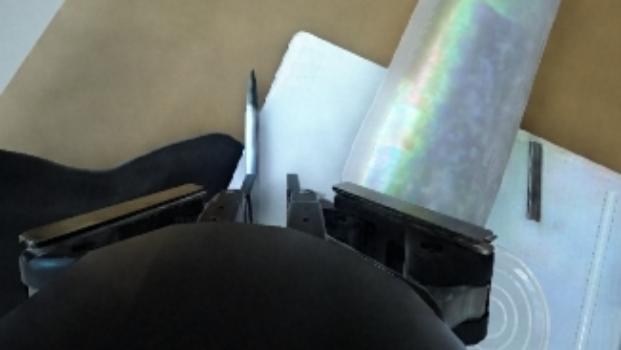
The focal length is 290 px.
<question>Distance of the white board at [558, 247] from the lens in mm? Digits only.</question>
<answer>236</answer>
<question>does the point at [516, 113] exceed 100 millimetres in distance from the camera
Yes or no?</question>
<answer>yes</answer>
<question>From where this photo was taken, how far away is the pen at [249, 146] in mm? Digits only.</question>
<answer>175</answer>
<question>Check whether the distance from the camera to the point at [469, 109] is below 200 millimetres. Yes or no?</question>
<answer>yes</answer>
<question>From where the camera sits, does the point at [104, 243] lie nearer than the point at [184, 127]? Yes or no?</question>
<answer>yes</answer>
